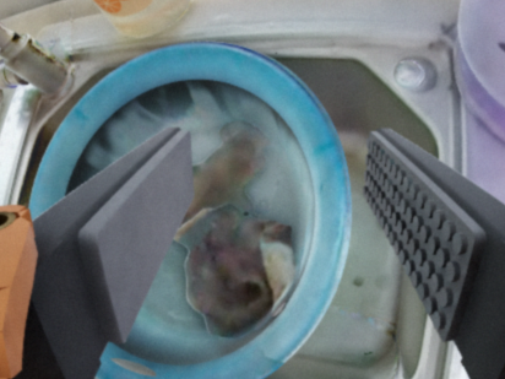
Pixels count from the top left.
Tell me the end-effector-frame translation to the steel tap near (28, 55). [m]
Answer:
0.253 left, 0.042 up, 0.238 forward
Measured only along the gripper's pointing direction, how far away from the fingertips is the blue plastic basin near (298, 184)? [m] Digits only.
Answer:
0.235
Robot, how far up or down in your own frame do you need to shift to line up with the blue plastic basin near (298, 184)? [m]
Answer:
0.096 down
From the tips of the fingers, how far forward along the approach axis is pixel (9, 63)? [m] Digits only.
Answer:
0.231
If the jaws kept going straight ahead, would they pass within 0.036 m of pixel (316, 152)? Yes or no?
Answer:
No.
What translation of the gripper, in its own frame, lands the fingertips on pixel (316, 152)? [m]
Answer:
0.031 right, 0.044 down, 0.165 forward
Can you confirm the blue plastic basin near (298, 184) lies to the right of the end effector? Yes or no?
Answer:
Yes.
